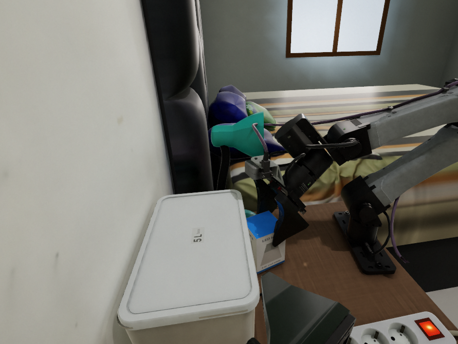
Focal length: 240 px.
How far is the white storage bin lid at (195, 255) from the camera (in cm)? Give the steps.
Actual size ≈ 16.4 cm
Opposite edges: (133, 265), (251, 247)
Size in the image = sqrt((251 - 133)^2 + (265 - 247)^2) = 119 px
Depth = focal length * actual size / size in the image = 240 * 16.4 / 119 = 33.1 cm
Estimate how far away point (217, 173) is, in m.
1.346
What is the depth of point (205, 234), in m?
0.391
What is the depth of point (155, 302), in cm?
28.7
